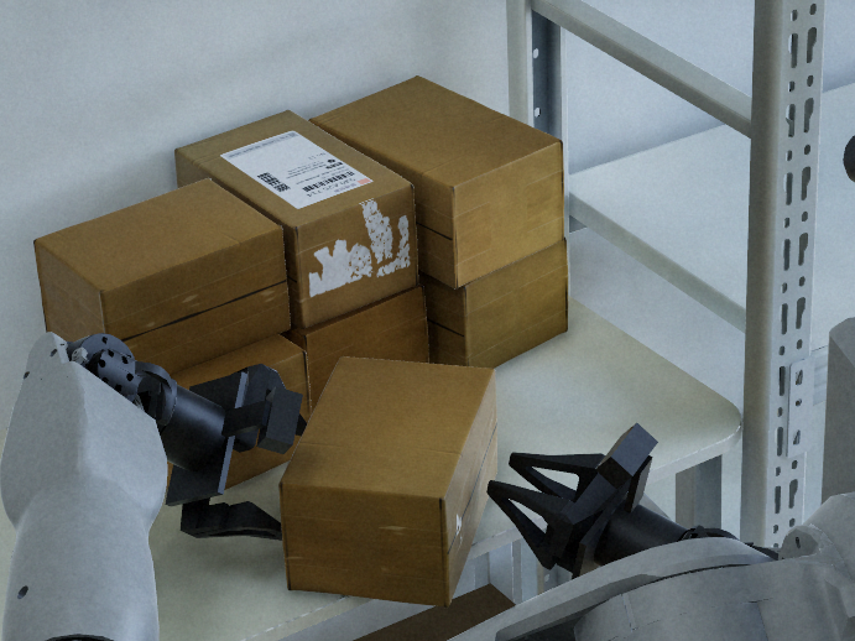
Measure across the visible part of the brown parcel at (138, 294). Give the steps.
Real size ≈ 21.5 cm
Opposite edges: (45, 327), (283, 243)
Size in the image = √((283 - 45)² + (327 - 243)²) = 252 px
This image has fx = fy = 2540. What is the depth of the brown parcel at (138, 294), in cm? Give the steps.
Distance from the camera = focal length × real size / size in the image = 2540 × 21.5 / 252 = 216.7 cm
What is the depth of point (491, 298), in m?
2.22
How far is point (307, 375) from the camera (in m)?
2.13
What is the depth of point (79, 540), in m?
1.72
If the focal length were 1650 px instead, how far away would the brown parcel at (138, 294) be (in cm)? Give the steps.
Distance from the camera = focal length × real size / size in the image = 1650 × 21.5 / 252 = 140.8 cm
